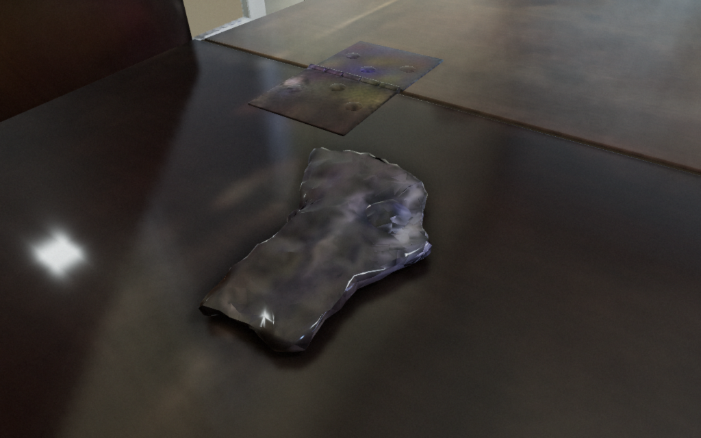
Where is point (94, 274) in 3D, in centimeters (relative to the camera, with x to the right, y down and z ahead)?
(-5.8, 1.3, 10.8)

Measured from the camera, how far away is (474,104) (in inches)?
6.47

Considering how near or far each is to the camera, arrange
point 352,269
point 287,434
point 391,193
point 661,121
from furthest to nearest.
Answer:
point 661,121, point 391,193, point 352,269, point 287,434

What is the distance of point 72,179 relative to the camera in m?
0.136

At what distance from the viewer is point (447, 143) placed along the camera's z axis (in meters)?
0.146

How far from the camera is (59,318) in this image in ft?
0.323

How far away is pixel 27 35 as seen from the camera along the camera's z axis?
0.162 m

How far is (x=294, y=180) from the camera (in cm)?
13.3

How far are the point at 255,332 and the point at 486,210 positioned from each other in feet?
0.215

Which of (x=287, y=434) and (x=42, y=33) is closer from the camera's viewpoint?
(x=287, y=434)

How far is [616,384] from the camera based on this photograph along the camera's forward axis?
85 millimetres

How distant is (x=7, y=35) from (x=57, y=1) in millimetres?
21

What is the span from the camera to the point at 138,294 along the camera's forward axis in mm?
103

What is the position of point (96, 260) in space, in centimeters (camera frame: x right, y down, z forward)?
(-6.0, 1.0, 11.1)

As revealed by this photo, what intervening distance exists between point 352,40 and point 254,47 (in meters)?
0.044

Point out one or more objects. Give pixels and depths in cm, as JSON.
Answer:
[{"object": "shiny crumpled wrapper", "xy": [283, 293], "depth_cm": 9.7}]

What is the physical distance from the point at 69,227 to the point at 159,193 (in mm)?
23

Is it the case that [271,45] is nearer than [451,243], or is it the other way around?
[451,243]
